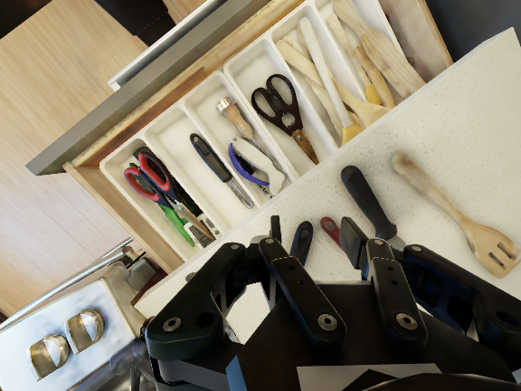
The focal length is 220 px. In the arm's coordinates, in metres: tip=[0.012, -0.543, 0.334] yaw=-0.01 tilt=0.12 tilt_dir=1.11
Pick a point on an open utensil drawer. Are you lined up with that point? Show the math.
Open utensil drawer: at (222, 25)
Spot straight below the gripper: (278, 178)
Error right in the image ~ -0.093 m
Error up in the image ~ 0.229 m
Image right, in the arm's axes = (cos(yaw), sin(yaw)) = (cos(-0.01), sin(-0.01)) = (1.000, -0.010)
Image up, in the arm's axes = (-sin(yaw), cos(yaw)) = (0.010, 1.000)
Move = error right * image right + error up * image up = -0.093 * (1.000, -0.010) + 0.229 * (0.010, 1.000) = (-0.091, 0.230) m
Goal = tip + move = (0.012, -0.543) + (-0.091, 0.230) = (-0.079, -0.313) m
Length of the move = sqrt((-0.091)**2 + 0.230**2) = 0.247 m
Lined up (within 0.02 m)? 0.247 >= 0.02, so no
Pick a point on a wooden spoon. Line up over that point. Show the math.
Wooden spoon: at (373, 113)
Spot straight below the gripper: (278, 178)
Error right in the image ~ 0.171 m
Error up in the image ~ 0.128 m
Image right, in the arm's axes = (cos(yaw), sin(yaw)) = (cos(-0.01), sin(-0.01)) = (1.000, -0.010)
Image up, in the arm's axes = (-sin(yaw), cos(yaw)) = (0.010, 1.000)
Move = error right * image right + error up * image up = 0.171 * (1.000, -0.010) + 0.128 * (0.010, 1.000) = (0.172, 0.126) m
Goal = tip + move = (0.012, -0.543) + (0.172, 0.126) = (0.184, -0.417) m
Length of the move = sqrt(0.172**2 + 0.126**2) = 0.213 m
Lined up already (within 0.02 m)? 0.213 >= 0.02, so no
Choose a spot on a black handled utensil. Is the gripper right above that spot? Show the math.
Black handled utensil: at (357, 182)
Spot straight below the gripper: (278, 178)
Error right in the image ~ 0.097 m
Error up in the image ~ 0.016 m
Image right, in the arm's axes = (cos(yaw), sin(yaw)) = (cos(-0.01), sin(-0.01)) = (1.000, -0.010)
Image up, in the arm's axes = (-sin(yaw), cos(yaw)) = (0.010, 1.000)
Move = error right * image right + error up * image up = 0.097 * (1.000, -0.010) + 0.016 * (0.010, 1.000) = (0.097, 0.015) m
Goal = tip + move = (0.012, -0.543) + (0.097, 0.015) = (0.109, -0.528) m
Length of the move = sqrt(0.097**2 + 0.015**2) = 0.098 m
Lined up (within 0.02 m)? 0.098 >= 0.02, so no
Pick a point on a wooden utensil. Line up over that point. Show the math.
Wooden utensil: at (386, 97)
Spot straight below the gripper: (278, 178)
Error right in the image ~ 0.211 m
Error up in the image ~ 0.164 m
Image right, in the arm's axes = (cos(yaw), sin(yaw)) = (cos(-0.01), sin(-0.01)) = (1.000, -0.010)
Image up, in the arm's axes = (-sin(yaw), cos(yaw)) = (0.010, 1.000)
Move = error right * image right + error up * image up = 0.211 * (1.000, -0.010) + 0.164 * (0.010, 1.000) = (0.213, 0.162) m
Goal = tip + move = (0.012, -0.543) + (0.213, 0.162) = (0.225, -0.381) m
Length of the move = sqrt(0.213**2 + 0.162**2) = 0.268 m
Lined up already (within 0.02 m)? 0.268 >= 0.02, so no
